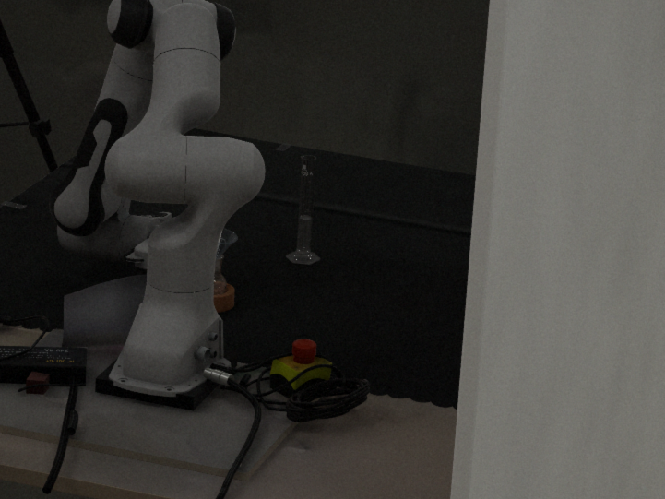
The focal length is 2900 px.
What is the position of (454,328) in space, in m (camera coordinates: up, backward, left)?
(-0.139, -5.099, -0.214)

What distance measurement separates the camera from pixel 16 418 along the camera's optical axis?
4.612 meters

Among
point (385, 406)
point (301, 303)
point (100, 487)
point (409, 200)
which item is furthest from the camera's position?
point (409, 200)

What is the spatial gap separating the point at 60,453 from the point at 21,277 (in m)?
0.809

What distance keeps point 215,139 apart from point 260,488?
0.591m

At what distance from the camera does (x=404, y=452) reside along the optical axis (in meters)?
4.607

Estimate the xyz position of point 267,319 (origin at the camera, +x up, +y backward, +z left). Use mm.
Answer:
(-123, -5091, 113)

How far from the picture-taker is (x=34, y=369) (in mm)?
4728

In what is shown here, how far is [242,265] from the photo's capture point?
532.9 cm

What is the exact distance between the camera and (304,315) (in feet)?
16.787

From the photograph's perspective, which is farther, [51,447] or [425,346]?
[425,346]

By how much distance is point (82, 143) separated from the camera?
5015 millimetres

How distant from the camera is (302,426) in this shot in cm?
467.8

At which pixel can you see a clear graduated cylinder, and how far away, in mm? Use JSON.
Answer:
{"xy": [307, 180], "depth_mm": 5304}

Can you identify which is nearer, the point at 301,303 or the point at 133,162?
the point at 133,162

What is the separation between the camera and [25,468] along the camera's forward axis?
4476mm

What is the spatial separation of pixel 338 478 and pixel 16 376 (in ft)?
1.936

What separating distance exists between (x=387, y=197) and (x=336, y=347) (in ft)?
2.551
